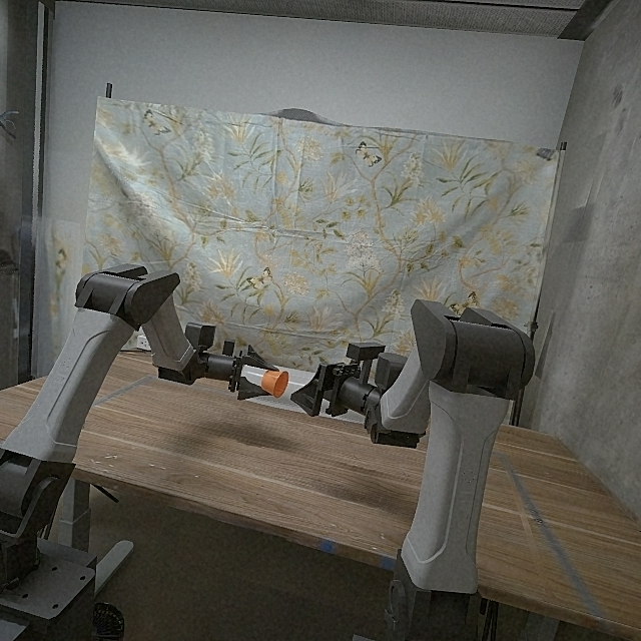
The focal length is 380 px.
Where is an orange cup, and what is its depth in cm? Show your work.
Pixel: (274, 380)
Endpoints: (269, 392), (280, 370)
Size in pixels = √((280 - 269)² + (392 - 370)²) = 25 px
Actual size ≈ 5.2 cm
Distance from the camera = focal length × actual size / size in pixels = 380 × 5.2 / 25 = 79.0 cm
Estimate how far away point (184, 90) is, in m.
2.028
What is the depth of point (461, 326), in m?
0.369
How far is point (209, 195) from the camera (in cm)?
128.6
